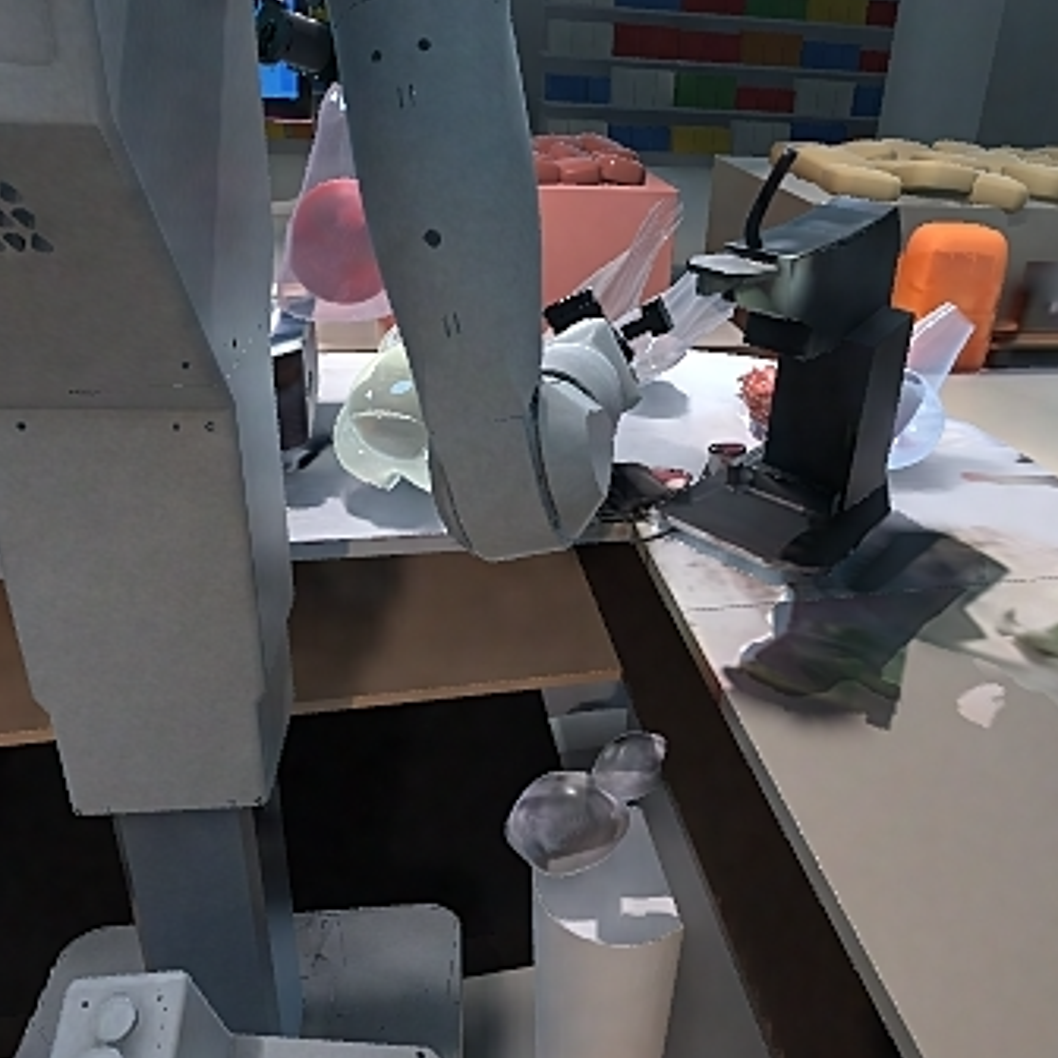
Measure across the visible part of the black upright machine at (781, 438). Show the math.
Real size ≈ 40.5 cm
Edges: (761, 566), (817, 208)
Size in the image = √((817 - 761)² + (566 - 208)²) = 362 px
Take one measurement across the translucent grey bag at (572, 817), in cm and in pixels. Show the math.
Real size ≈ 19.0 cm
Edges: (513, 849), (661, 772)
Size in the image = √((661 - 513)² + (849 - 772)²) = 167 px
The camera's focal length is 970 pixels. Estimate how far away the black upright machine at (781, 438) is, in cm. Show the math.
Depth = focal length × real size / size in the image = 970 × 40.5 / 362 = 108.5 cm
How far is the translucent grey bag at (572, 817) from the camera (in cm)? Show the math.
Depth = focal length × real size / size in the image = 970 × 19.0 / 167 = 110.4 cm
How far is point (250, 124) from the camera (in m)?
0.767
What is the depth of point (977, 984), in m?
0.640
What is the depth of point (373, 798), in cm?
168.9
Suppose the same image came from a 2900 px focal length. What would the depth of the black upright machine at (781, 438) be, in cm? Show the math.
Depth = focal length × real size / size in the image = 2900 × 40.5 / 362 = 324.4 cm
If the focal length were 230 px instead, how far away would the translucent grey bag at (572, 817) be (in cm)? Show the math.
Depth = focal length × real size / size in the image = 230 × 19.0 / 167 = 26.2 cm
